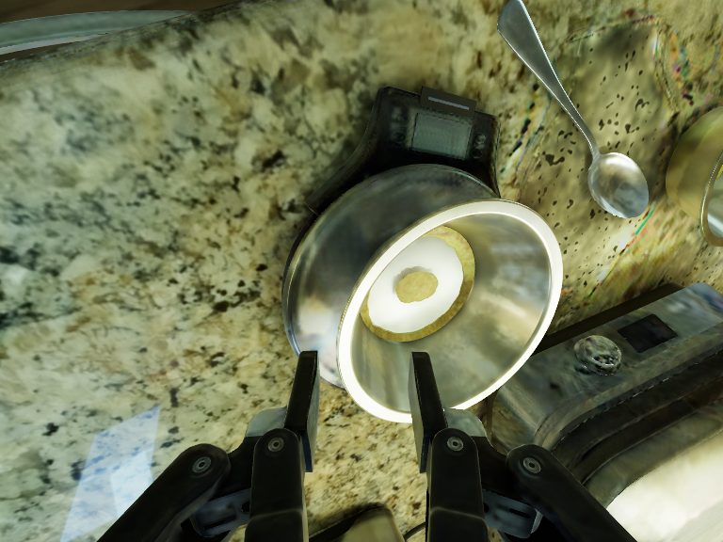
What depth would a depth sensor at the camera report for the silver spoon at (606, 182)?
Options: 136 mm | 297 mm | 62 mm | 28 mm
297 mm

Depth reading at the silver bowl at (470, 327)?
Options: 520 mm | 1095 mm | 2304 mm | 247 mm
247 mm

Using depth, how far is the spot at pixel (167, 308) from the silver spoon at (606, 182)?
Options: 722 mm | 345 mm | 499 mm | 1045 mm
345 mm

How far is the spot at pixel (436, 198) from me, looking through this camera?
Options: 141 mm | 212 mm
212 mm

